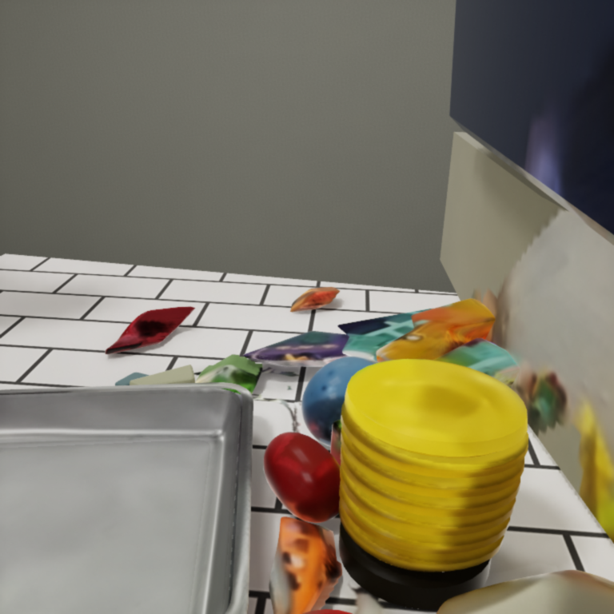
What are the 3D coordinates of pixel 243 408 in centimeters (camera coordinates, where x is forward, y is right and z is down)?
(45.8, -4.3, 6.8)

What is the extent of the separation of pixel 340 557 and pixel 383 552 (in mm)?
41

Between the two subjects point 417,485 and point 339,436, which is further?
point 339,436

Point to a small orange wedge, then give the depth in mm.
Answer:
(318,298), 708 mm

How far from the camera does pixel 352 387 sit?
0.352 meters

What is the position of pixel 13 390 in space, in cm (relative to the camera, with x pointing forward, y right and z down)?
(47.0, -20.4, 5.8)

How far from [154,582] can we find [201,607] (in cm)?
3.2

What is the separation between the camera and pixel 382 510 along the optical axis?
0.332m

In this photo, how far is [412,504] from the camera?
32.0 centimetres

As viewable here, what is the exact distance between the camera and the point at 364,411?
12.97 inches

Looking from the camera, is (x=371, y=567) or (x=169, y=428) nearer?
(x=371, y=567)

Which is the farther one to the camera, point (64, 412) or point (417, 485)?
point (64, 412)

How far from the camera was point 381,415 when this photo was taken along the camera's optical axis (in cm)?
32.4

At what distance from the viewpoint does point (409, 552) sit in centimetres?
33.5

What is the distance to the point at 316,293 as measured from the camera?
0.711m

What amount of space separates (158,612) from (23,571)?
0.079 m

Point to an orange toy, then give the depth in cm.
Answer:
(304, 544), 35.4 cm

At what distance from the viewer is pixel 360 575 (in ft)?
1.147

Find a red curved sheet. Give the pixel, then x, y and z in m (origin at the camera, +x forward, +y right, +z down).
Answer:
(153, 320), at (0.631, -0.142, 0.013)

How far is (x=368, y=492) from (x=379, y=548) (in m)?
0.032
